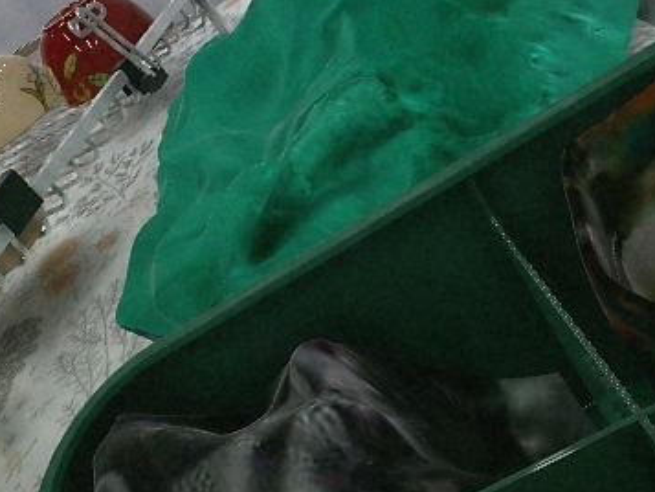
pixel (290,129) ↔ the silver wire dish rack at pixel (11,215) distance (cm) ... 18
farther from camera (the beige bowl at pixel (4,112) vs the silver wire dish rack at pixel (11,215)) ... beige bowl
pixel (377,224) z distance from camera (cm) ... 16
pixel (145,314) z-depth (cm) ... 28
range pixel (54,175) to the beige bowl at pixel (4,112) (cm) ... 26
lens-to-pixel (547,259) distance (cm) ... 17
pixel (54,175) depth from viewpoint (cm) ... 40
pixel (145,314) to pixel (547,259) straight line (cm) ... 17
